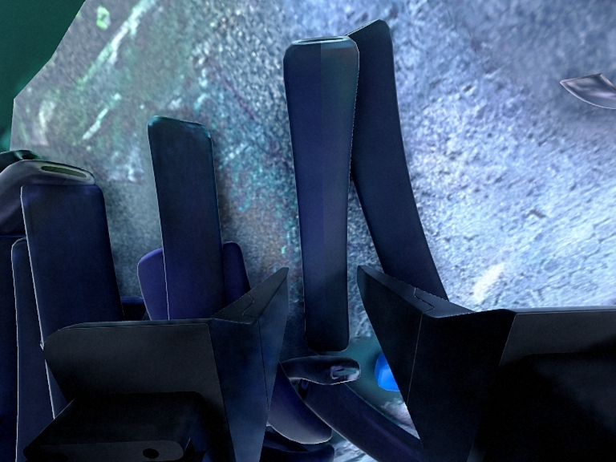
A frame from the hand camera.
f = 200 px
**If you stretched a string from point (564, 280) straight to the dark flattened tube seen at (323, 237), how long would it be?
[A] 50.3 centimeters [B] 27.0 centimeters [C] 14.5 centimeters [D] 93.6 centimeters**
C

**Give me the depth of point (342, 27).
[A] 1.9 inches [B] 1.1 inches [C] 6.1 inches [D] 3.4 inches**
D

